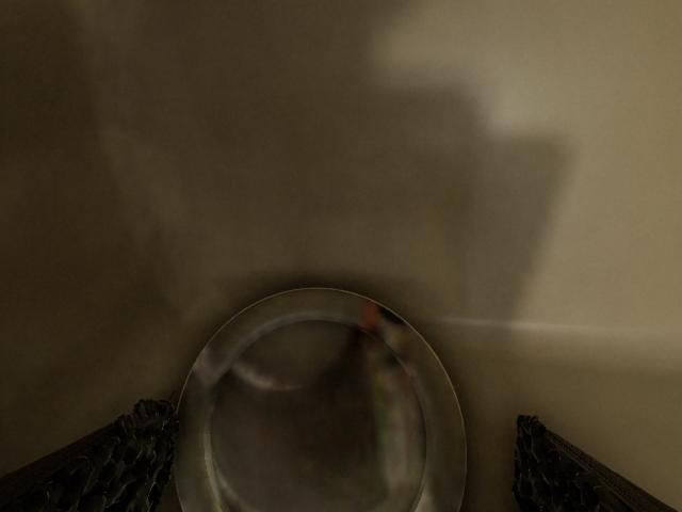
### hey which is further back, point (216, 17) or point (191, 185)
Point (191, 185), by depth.

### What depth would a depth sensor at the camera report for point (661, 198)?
Estimated at 8.9 cm.

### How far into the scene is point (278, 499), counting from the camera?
It's 9.0 cm away.

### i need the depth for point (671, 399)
10.1 cm, roughly.

